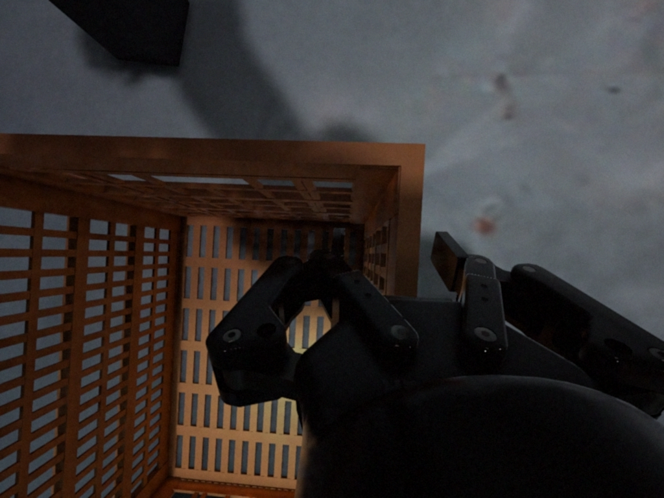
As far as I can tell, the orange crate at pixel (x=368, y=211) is 0.296 meters from the camera.
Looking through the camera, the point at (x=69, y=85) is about 0.458 meters away.
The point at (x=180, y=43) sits 0.442 meters from the camera.
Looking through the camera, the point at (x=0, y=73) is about 0.466 meters away.
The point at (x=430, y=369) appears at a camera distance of 0.071 meters.
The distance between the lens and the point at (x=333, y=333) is 0.083 meters.
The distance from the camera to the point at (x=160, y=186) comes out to 0.232 meters.
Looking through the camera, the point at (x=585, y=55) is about 0.411 meters away.
